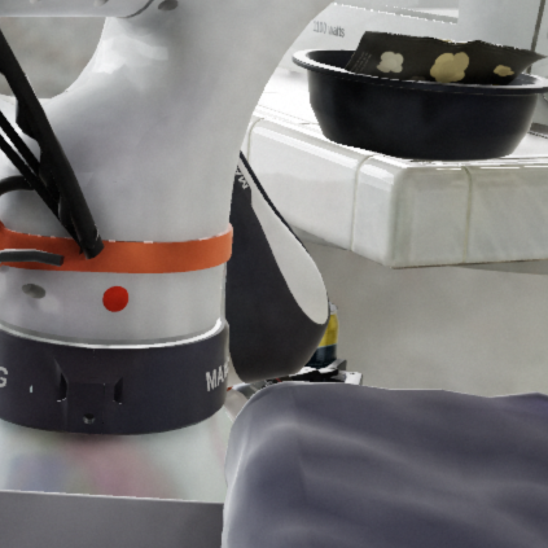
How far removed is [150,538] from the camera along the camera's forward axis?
27.97 inches

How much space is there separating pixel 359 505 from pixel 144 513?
0.140 meters

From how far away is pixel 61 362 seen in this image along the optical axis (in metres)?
0.844

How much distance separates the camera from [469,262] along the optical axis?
1270mm

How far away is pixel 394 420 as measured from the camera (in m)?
0.707

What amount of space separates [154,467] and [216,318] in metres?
0.086

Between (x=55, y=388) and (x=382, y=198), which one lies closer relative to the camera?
(x=55, y=388)

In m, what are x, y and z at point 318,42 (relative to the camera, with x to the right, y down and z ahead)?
(0.036, -0.187, 1.566)

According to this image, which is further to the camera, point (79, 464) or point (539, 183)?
point (539, 183)

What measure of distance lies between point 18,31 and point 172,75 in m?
0.351

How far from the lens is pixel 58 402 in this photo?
2.767 ft

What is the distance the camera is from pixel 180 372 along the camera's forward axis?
861 mm

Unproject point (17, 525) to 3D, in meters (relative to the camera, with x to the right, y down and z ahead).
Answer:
(-0.095, 0.093, 0.714)

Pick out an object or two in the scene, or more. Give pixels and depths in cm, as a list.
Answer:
- black round container (428, 112): 126.7 cm

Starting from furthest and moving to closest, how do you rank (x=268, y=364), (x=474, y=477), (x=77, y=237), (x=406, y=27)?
1. (x=406, y=27)
2. (x=268, y=364)
3. (x=77, y=237)
4. (x=474, y=477)

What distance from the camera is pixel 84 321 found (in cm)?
84.9

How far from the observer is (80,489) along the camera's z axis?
0.828 m

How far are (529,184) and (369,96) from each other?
120 mm
